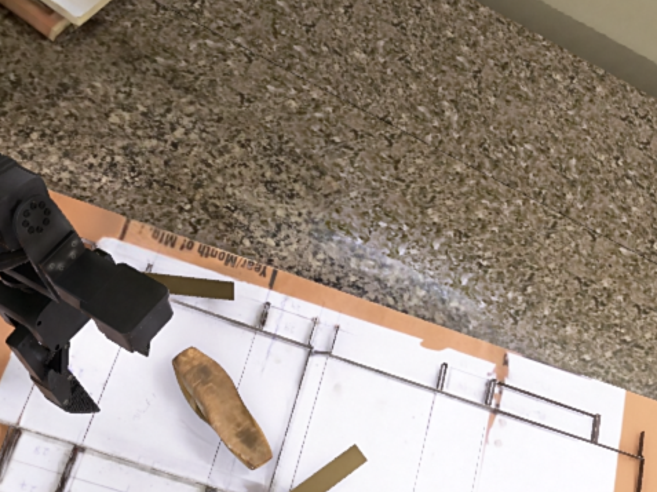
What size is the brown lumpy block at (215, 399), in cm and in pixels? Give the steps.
True size ≈ 14.6 cm
Opposite edges: (183, 351), (260, 467)
Apparent size = √((260 − 183)² + (467 − 351)²) = 139 px
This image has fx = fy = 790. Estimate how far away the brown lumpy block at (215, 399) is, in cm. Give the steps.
Distance = focal length × true size / apparent size = 790 × 14.6 / 139 = 83.0 cm
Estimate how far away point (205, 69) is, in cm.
100.9
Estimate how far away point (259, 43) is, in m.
1.043
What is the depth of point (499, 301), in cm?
100.1
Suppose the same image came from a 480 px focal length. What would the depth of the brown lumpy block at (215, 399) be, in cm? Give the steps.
Distance = focal length × true size / apparent size = 480 × 14.6 / 139 = 50.4 cm
